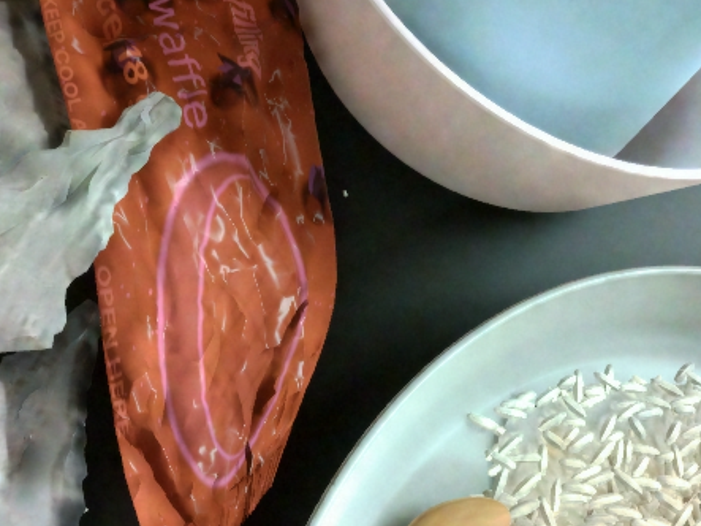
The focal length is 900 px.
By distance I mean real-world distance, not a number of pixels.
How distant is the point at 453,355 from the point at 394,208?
4.3cm

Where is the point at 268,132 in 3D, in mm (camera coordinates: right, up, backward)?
(-14, 23, -160)

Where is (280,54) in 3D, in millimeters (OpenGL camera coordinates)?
(-13, 38, -168)

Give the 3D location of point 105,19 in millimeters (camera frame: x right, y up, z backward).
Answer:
(-40, 40, -151)

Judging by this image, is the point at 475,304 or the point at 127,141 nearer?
the point at 127,141

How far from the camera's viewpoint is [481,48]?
159 millimetres

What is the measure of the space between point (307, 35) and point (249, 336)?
6.5cm

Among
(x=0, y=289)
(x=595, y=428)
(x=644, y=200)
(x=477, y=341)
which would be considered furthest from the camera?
(x=644, y=200)

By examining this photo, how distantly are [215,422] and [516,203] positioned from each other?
7.6cm

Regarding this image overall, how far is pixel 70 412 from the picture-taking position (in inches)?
5.55

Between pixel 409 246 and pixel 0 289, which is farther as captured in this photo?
pixel 409 246

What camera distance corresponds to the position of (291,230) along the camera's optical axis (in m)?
0.16

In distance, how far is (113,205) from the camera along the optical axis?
0.454 feet

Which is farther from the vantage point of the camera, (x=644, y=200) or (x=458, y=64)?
(x=644, y=200)

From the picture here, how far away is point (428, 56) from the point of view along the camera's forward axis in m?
0.14

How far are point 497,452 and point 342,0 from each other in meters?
0.09

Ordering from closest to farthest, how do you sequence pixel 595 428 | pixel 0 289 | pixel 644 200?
pixel 0 289, pixel 595 428, pixel 644 200

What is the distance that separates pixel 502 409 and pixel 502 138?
0.179 ft

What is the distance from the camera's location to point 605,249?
19.5 cm

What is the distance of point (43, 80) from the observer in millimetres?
150

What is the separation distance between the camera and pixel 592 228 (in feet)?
0.64

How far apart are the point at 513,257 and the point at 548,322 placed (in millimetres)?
23

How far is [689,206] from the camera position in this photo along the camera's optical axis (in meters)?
0.21
